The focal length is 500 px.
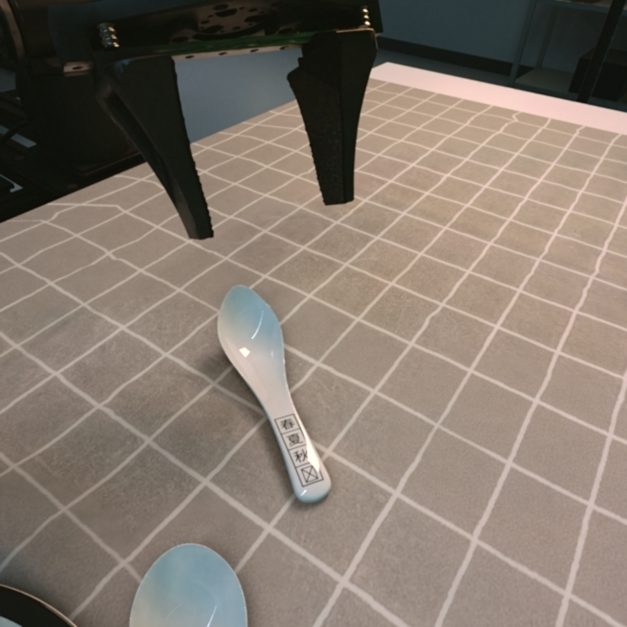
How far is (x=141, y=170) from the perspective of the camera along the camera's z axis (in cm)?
48.1

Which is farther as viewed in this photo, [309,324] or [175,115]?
[309,324]

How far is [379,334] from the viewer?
1.032 feet

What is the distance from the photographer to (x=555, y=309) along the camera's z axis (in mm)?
338

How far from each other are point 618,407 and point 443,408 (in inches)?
3.88

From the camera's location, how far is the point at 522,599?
19.9 centimetres

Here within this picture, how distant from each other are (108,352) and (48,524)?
0.355 ft

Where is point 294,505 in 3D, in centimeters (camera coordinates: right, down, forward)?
(-0.9, 8.8, 22.6)

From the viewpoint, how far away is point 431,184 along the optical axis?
47.3 centimetres

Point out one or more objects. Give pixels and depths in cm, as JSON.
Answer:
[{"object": "white spoon", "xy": [246, 332], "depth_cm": 29.9}]

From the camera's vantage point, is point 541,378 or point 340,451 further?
point 541,378

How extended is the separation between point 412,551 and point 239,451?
0.302 feet

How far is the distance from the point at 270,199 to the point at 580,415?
29.7cm

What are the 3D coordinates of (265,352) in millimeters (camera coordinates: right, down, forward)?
(-28, 23, 294)

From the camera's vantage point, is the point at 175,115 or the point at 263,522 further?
the point at 263,522

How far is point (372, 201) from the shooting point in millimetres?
446

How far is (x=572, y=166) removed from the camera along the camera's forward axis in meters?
0.514

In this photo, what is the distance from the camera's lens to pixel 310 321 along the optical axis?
322 mm
